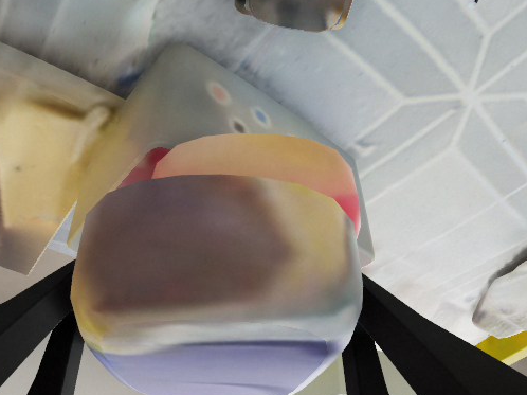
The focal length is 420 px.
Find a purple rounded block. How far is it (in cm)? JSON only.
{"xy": [289, 255], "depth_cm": 7.1}
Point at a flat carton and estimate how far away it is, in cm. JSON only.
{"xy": [44, 133], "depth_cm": 21.5}
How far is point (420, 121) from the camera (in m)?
0.216
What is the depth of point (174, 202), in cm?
7.6
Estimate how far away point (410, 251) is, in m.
0.344
